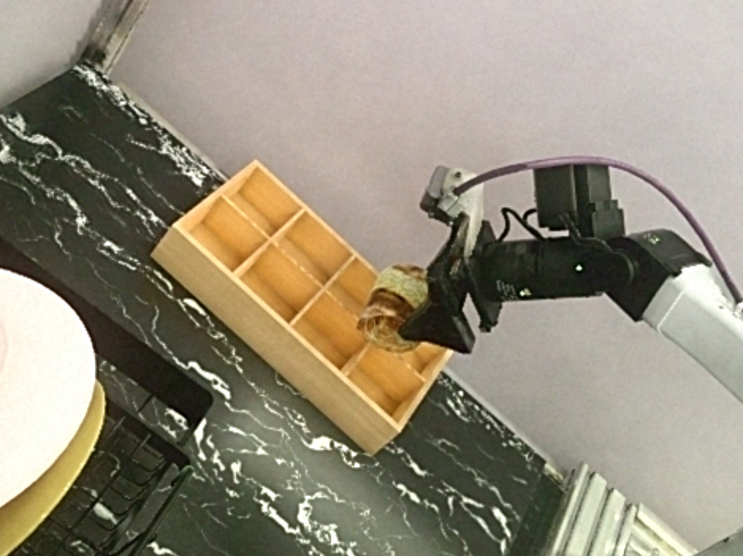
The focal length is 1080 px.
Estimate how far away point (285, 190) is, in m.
1.200
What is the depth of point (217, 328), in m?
1.099
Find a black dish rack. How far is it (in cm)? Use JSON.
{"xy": [119, 341], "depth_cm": 92.9}
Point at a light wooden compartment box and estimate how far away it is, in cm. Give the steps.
Location: (279, 308)
Edge pixels: (199, 204), (418, 404)
Apparent size = √((418 - 199)² + (404 - 204)²) = 297 px
Physical size ≈ 31.3 cm
Distance from the camera = focal length · physical size / apparent size = 1080 · 31.3 / 297 = 113.8 cm
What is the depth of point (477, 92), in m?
1.147
